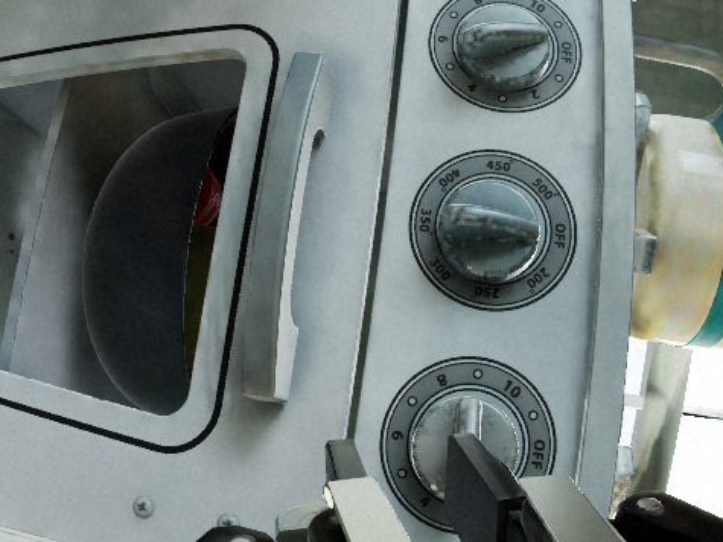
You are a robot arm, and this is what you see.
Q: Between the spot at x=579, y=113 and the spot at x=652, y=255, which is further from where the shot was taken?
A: the spot at x=652, y=255
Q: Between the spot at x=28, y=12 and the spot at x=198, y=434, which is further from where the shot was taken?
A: the spot at x=28, y=12
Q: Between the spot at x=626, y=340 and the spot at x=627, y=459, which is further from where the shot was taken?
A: the spot at x=627, y=459
